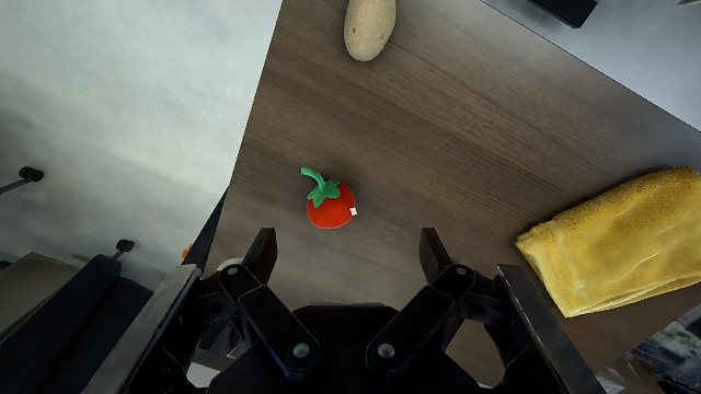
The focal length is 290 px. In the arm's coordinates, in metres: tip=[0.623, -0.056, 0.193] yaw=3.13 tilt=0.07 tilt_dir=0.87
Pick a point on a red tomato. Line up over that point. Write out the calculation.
Red tomato: at (341, 206)
Spot straight below the gripper: (354, 156)
Error right in the image ≈ -0.012 m
Error up in the image ≈ -0.037 m
Image right, in the arm's axes = (cos(yaw), sin(yaw)) = (cos(3.13), sin(3.13)) = (-1.000, 0.012)
Image up, in the arm's axes = (-sin(yaw), cos(yaw)) = (-0.012, -1.000)
Move = error right × image right + error up × image up = -0.012 × (-1.000, 0.012) + (-0.037) × (-0.012, -1.000) = (0.012, 0.037) m
Goal = tip + move = (0.623, -0.056) + (0.012, 0.037) = (0.635, -0.019) m
Length of the move = √(0.012² + 0.037²) = 0.039 m
Lined up before the move (within 0.02 m)? 0.039 ≥ 0.02, so no
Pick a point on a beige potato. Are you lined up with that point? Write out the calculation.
Beige potato: at (380, 19)
Spot straight below the gripper: (354, 156)
Error right in the image ≈ 0.021 m
Error up in the image ≈ 0.125 m
Image right, in the arm's axes = (cos(yaw), sin(yaw)) = (cos(3.13), sin(3.13)) = (-1.000, 0.012)
Image up, in the arm's axes = (-sin(yaw), cos(yaw)) = (-0.012, -1.000)
Move = error right × image right + error up × image up = 0.021 × (-1.000, 0.012) + 0.125 × (-0.012, -1.000) = (-0.023, -0.125) m
Goal = tip + move = (0.623, -0.056) + (-0.023, -0.125) = (0.600, -0.181) m
Length of the move = √((-0.023)² + (-0.125)²) = 0.127 m
Lined up (within 0.02 m)? 0.127 ≥ 0.02, so no
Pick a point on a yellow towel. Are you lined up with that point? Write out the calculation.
Yellow towel: at (617, 253)
Spot straight below the gripper: (354, 156)
Error right in the image ≈ 0.307 m
Error up in the image ≈ -0.106 m
Image right, in the arm's axes = (cos(yaw), sin(yaw)) = (cos(3.13), sin(3.13)) = (-1.000, 0.012)
Image up, in the arm's axes = (-sin(yaw), cos(yaw)) = (-0.012, -1.000)
Move = error right × image right + error up × image up = 0.307 × (-1.000, 0.012) + (-0.106) × (-0.012, -1.000) = (-0.306, 0.110) m
Goal = tip + move = (0.623, -0.056) + (-0.306, 0.110) = (0.317, 0.054) m
Length of the move = √((-0.306)² + 0.110²) = 0.325 m
Lined up (within 0.02 m)? 0.325 ≥ 0.02, so no
